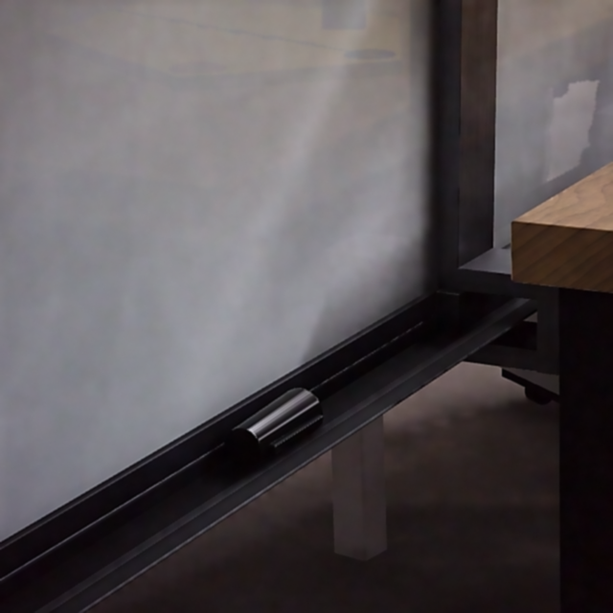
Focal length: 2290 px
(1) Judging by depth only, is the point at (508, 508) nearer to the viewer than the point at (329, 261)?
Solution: no
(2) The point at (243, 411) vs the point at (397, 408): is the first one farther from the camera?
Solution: no
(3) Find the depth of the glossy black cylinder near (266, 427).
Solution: 666 mm
